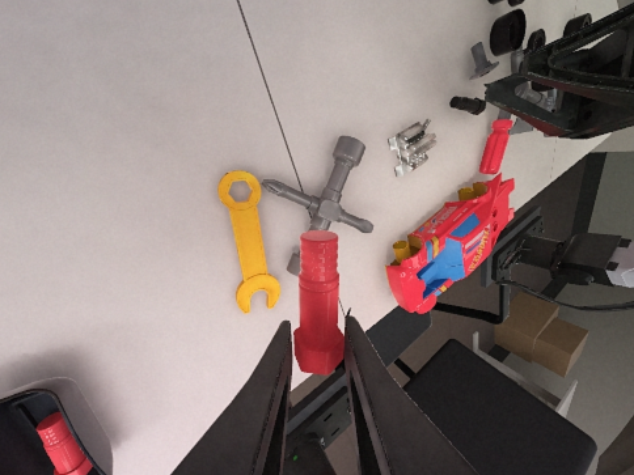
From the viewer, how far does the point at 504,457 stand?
2.057 feet

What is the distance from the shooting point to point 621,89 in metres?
0.136

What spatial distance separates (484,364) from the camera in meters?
0.809

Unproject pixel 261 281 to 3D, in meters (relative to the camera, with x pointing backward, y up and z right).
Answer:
(-0.229, -0.043, -0.054)

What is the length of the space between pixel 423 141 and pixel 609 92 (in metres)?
0.142

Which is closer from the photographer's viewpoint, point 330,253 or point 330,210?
point 330,253

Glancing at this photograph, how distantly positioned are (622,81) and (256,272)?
11.33 inches

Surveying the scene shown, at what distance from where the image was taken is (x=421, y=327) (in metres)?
0.932

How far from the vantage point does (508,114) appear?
333 millimetres

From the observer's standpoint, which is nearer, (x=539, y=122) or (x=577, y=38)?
(x=577, y=38)

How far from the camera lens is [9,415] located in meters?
0.164

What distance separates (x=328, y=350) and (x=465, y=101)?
13.94 inches

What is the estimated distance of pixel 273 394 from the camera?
0.061 meters

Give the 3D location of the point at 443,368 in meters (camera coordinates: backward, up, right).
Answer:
(-0.832, -0.471, 0.453)

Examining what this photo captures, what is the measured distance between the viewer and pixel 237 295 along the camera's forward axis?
8.65 inches

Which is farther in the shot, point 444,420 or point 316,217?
point 444,420

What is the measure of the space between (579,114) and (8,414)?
0.477m
